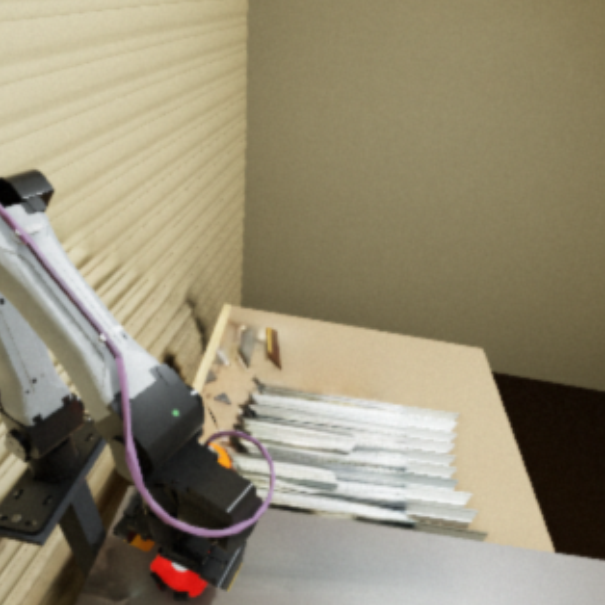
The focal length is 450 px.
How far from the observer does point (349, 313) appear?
2400 millimetres

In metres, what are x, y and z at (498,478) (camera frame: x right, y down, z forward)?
(0.332, 0.305, 0.747)

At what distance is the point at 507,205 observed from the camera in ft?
6.529

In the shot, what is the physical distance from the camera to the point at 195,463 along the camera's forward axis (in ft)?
1.323

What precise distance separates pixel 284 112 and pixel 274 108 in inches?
1.64

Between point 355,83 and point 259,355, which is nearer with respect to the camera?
point 259,355

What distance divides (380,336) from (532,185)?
4.203ft

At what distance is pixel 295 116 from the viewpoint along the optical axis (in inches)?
76.33

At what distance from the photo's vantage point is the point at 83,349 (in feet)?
1.177

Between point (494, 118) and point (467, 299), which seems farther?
point (467, 299)

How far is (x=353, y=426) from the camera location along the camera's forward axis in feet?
2.592

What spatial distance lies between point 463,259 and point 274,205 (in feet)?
2.975

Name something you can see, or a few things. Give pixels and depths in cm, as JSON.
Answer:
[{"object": "light tan table", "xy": [301, 347], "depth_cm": 99.1}]

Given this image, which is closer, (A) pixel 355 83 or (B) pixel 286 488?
(B) pixel 286 488

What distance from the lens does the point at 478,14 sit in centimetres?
167.9

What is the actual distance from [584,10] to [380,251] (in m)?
1.067

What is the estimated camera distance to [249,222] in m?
2.217

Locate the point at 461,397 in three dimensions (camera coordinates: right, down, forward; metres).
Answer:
(0.320, 0.200, 0.906)
